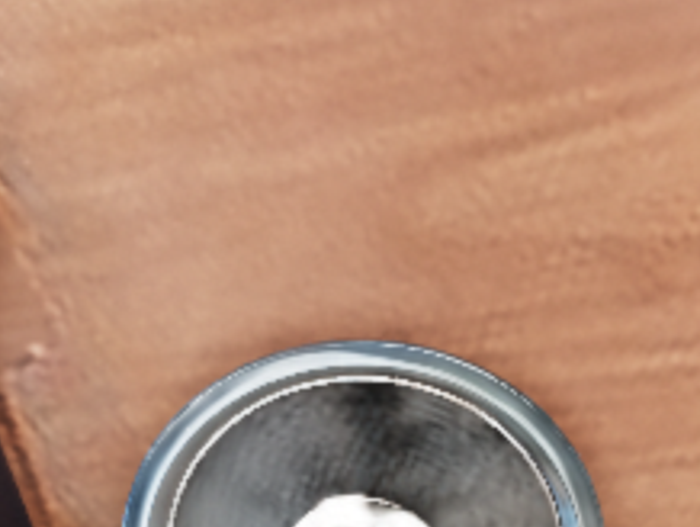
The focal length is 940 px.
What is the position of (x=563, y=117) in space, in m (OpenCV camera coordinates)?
(0.038, -0.026, 0.169)

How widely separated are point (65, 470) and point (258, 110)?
0.270 feet

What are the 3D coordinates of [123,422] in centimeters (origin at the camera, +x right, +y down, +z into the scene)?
(-4.5, 3.2, 18.7)

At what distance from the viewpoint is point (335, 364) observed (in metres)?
0.177

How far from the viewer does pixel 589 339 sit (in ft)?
0.584

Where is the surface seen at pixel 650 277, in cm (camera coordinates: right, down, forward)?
(5.7, 0.3, 17.5)

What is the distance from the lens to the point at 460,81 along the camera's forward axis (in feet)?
0.555

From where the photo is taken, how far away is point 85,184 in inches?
6.97

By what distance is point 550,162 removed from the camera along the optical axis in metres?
0.171

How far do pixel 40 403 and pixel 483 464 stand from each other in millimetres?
88

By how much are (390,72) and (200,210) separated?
42 mm

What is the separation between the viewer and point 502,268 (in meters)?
0.176

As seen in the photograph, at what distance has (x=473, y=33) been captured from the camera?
0.167 metres

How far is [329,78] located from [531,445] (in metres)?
0.079

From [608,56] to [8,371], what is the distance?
0.416 ft

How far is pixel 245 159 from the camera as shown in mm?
174

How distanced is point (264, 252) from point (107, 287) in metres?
0.031

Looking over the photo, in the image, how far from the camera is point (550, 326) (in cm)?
17.8
